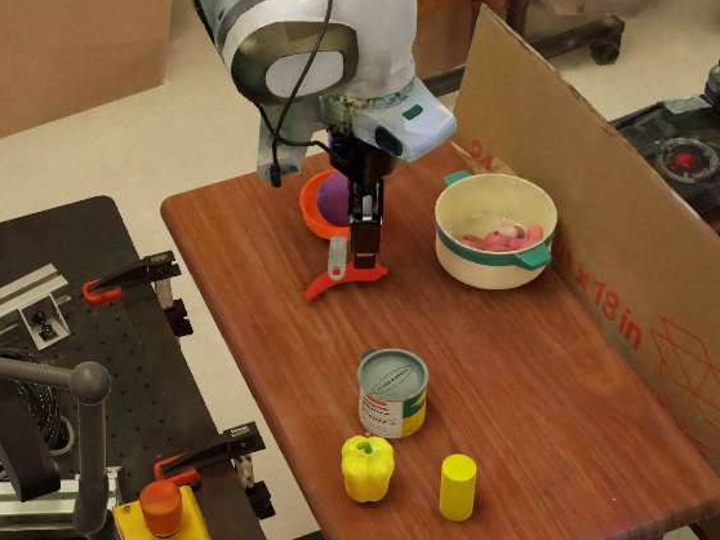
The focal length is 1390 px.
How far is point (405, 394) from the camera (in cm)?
128.6
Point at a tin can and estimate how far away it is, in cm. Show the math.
Location: (391, 421)
Opposite edges: (358, 410), (424, 414)
Apparent span = √((424 - 358)² + (414 - 410)²) = 66 px
Physical span ≈ 6.2 cm
Depth = focal length · physical span / apparent span = 1390 · 6.2 / 66 = 130.6 cm
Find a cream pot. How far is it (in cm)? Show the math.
Location: (516, 207)
Opposite edges: (436, 226), (552, 236)
Apparent span = √((552 - 436)² + (236 - 226)²) = 116 px
Physical span ≈ 11.8 cm
Depth = focal length · physical span / apparent span = 1390 · 11.8 / 116 = 141.4 cm
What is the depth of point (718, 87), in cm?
175.7
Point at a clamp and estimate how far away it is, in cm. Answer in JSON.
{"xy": [161, 274], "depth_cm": 152.3}
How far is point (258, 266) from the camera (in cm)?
149.3
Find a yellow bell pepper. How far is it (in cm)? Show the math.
Location: (363, 474)
Opposite edges: (368, 438), (368, 500)
Apparent span = 500 - 438 = 62 px
Physical span ≈ 5.7 cm
Depth = focal length · physical span / apparent span = 1390 · 5.7 / 62 = 127.8 cm
